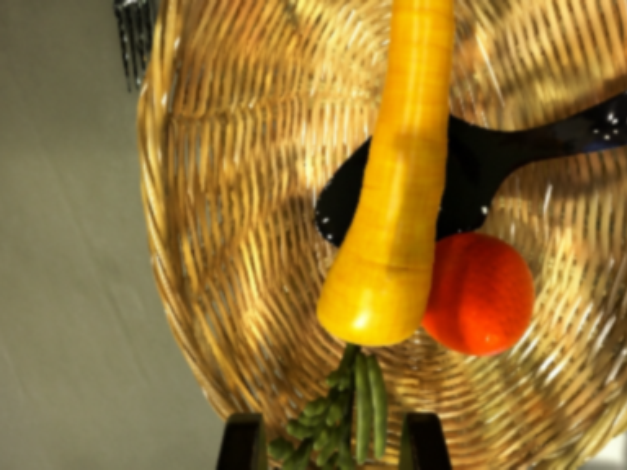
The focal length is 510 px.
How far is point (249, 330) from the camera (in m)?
0.197
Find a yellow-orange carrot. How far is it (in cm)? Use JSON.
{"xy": [377, 253], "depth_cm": 16.7}
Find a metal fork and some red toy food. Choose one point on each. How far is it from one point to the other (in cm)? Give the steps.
Metal fork: at (139, 10), depth ≈ 28.4 cm
Red toy food: at (471, 286), depth ≈ 17.4 cm
Offset across the image ≈ 20.9 cm
Depth offset = 28.4 - 17.4 = 11.0 cm
Straight-line distance = √(offset across the image² + depth offset²) = √(20.9² + 11.0²) = 23.6 cm
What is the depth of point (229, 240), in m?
0.187
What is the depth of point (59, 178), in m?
0.359
